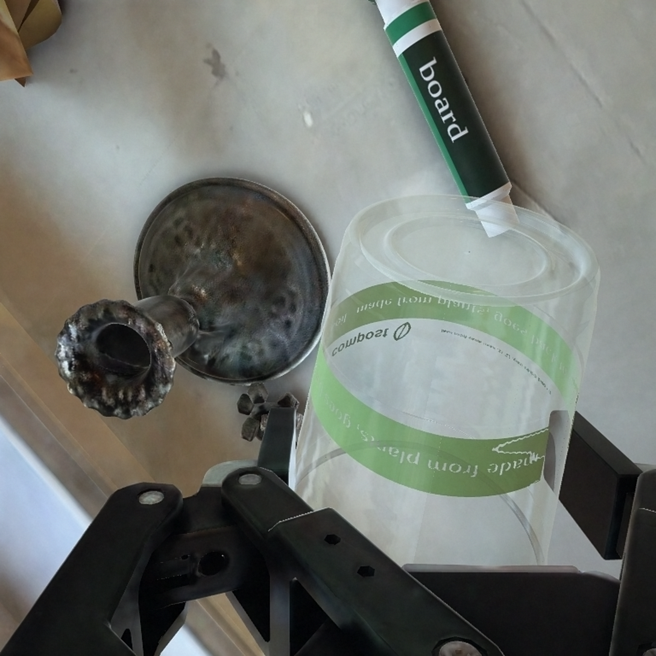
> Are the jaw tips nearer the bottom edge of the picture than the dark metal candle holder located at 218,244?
Yes.
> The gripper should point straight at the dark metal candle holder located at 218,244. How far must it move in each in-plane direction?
Left: 7.1 cm / up: 4.4 cm.
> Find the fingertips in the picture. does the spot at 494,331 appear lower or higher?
Higher.
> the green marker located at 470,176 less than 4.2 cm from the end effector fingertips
No.
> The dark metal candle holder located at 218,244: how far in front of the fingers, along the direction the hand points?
Approx. 8.7 cm.
